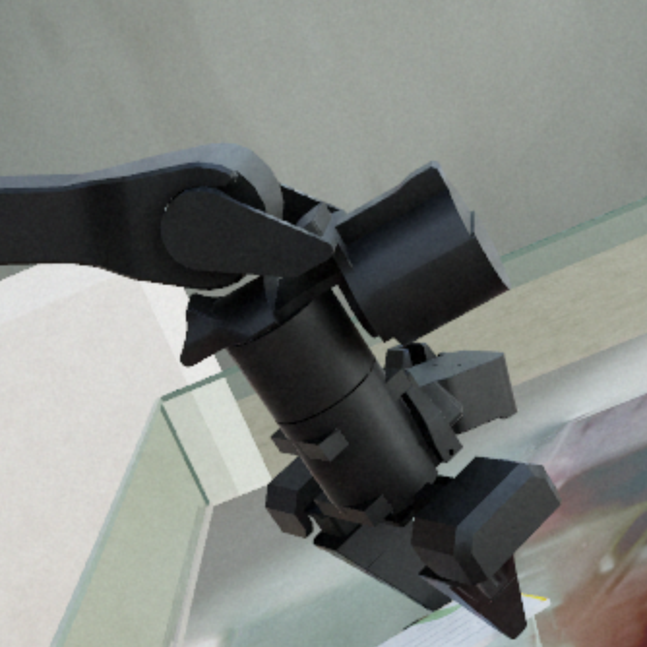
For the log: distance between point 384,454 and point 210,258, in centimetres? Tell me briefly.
Straight line: 12 centimetres.

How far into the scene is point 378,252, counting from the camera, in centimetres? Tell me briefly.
Approximately 63 centimetres.

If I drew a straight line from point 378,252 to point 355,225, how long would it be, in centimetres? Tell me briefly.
The distance is about 2 centimetres.

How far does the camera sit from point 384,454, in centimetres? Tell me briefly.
Around 66 centimetres.

